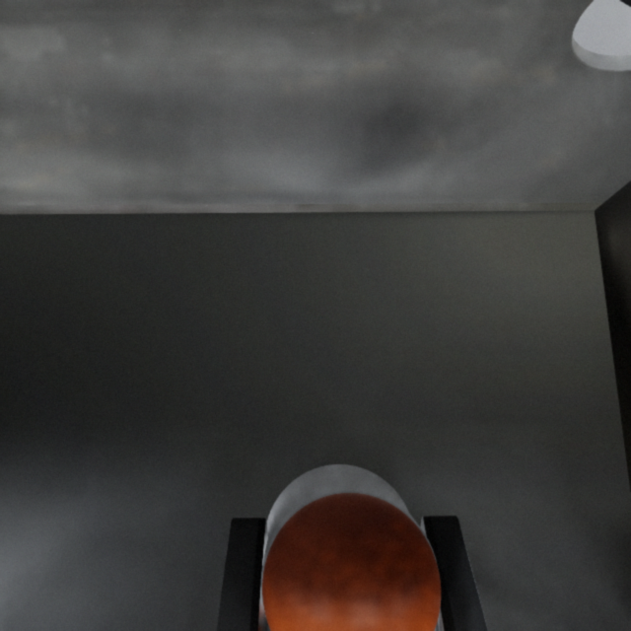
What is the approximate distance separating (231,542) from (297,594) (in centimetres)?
2.4

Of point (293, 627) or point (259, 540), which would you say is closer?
point (293, 627)

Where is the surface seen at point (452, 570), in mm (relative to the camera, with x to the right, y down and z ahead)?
(24, 45, 105)

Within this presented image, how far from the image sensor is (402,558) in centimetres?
9.0

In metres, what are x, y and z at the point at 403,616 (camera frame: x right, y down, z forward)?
(0.013, 0.045, 0.087)

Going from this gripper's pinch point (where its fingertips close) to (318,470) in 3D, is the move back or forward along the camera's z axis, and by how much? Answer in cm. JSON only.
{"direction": "forward", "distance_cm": 2.0}

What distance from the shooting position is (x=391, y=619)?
0.087m

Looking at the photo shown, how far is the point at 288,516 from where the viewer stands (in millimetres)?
103

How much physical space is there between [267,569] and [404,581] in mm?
22

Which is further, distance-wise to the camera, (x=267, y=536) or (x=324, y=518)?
(x=267, y=536)

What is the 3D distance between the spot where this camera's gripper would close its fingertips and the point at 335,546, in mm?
33

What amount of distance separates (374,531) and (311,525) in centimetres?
1.0

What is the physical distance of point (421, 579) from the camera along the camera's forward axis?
3.56 inches

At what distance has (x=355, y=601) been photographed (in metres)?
0.087

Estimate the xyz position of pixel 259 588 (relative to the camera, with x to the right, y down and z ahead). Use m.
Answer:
(-0.009, 0.047, 0.101)

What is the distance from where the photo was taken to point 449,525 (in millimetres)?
112

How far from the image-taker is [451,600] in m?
0.100

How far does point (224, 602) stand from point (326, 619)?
0.83 inches

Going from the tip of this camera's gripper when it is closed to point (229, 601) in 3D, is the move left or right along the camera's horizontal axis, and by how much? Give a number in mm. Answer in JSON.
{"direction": "left", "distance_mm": 20}

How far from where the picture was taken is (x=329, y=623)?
0.086 meters

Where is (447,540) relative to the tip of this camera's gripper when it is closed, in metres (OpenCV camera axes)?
(0.018, -0.005, -0.011)

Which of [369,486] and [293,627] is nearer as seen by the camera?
[293,627]

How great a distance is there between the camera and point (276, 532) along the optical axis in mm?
102

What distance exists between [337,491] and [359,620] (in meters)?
0.022
